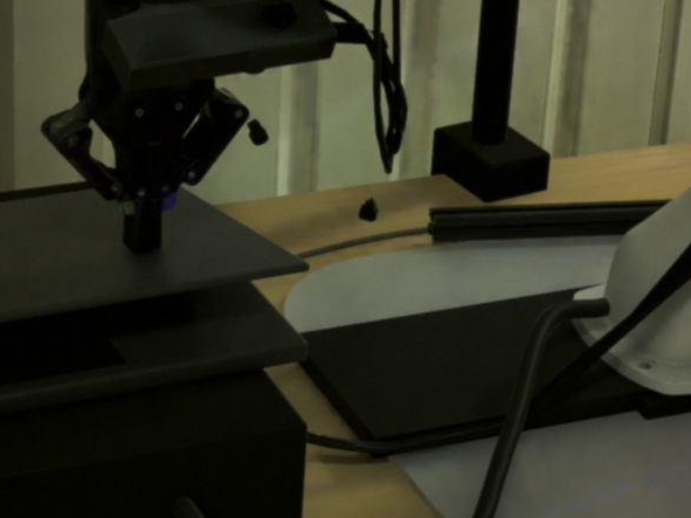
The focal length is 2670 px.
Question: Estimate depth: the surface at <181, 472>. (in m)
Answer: 1.55 m

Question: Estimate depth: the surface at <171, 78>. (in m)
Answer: 1.48 m

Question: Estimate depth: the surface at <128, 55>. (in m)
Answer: 1.46 m

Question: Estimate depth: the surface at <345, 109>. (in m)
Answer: 2.84 m

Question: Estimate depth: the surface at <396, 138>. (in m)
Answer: 1.54 m

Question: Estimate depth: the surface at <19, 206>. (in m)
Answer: 1.75 m

